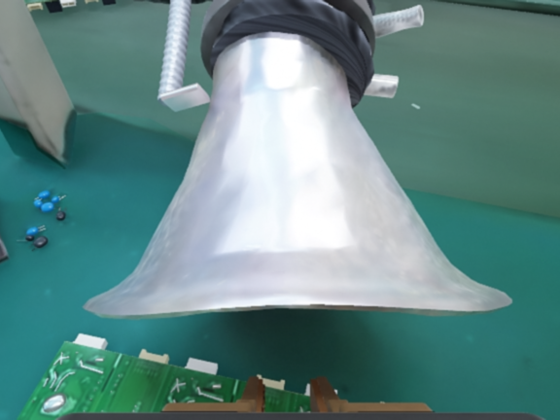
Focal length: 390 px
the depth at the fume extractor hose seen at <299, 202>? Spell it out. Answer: thirteen centimetres
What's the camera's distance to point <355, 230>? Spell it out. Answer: thirteen centimetres
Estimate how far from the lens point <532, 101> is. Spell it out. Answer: forty-three centimetres
